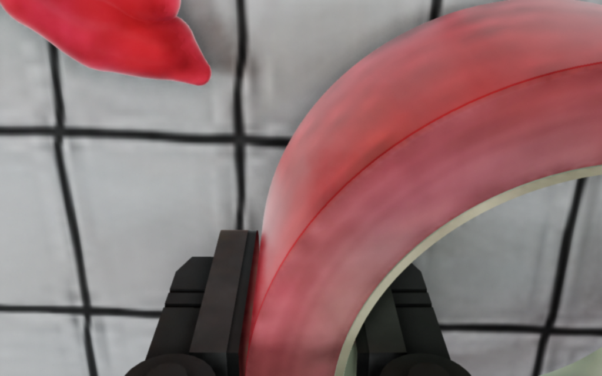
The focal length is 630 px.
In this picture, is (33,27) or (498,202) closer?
(498,202)

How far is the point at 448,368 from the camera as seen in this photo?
80 mm

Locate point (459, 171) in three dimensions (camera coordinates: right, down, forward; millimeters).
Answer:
(19, -2, 76)

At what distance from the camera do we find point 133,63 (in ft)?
0.361

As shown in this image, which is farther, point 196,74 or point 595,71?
point 196,74

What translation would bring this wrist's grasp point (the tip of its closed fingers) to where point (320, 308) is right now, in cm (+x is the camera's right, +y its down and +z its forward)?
(0.3, -0.3, -3.1)

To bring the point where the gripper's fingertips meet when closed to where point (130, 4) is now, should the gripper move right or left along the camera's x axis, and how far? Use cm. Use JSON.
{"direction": "left", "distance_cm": 2.8}

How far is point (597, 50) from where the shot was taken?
0.248 feet

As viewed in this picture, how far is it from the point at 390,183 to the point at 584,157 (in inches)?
0.91

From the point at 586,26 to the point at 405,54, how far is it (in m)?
0.027

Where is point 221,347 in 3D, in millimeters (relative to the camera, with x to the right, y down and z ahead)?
(-11, 22, 86)

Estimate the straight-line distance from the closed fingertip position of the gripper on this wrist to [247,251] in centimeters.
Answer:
1.4

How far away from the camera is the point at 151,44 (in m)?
0.109

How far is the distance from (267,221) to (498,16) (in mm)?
51

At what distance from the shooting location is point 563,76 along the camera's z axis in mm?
71

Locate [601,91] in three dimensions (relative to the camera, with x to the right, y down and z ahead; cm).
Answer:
(3.4, -1.1, 7.2)

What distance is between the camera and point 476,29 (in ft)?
0.318

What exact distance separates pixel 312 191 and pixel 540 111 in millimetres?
31

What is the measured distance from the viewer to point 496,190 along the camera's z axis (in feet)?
0.254

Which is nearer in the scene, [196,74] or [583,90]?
[583,90]

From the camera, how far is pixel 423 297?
0.338ft

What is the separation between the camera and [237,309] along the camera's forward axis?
93 millimetres

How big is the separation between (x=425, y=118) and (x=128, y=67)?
59 mm

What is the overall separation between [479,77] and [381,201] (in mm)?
20
